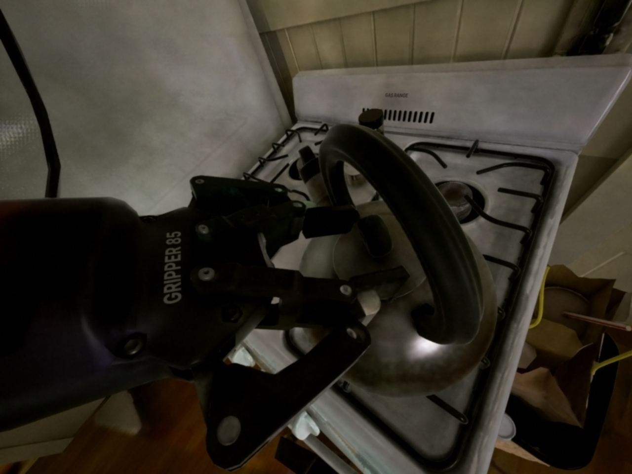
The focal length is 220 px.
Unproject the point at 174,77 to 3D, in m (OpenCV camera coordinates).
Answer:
(-0.298, -0.334, 0.463)

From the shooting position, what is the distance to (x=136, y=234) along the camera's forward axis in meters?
0.09

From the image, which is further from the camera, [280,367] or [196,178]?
[280,367]

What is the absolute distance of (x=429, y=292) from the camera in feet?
0.49

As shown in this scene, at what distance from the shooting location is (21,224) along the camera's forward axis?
60mm

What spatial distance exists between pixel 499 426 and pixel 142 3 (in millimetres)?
788

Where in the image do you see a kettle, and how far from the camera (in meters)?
[448,307], 0.084 meters

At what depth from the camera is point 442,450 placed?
0.731ft

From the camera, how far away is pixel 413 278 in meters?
0.15

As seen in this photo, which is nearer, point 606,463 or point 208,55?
point 208,55

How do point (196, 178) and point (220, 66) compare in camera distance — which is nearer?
point (196, 178)

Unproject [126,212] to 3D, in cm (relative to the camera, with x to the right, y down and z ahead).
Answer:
(-7.3, -1.0, 8.5)

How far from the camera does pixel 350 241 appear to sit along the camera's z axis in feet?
0.58

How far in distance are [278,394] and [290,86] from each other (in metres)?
0.86

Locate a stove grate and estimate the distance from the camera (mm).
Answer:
(508, 306), 259 mm

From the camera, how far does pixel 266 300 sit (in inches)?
3.63

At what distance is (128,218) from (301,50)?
725 mm

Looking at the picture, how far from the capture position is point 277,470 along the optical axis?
955 millimetres

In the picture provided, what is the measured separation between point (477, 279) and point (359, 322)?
0.152 feet
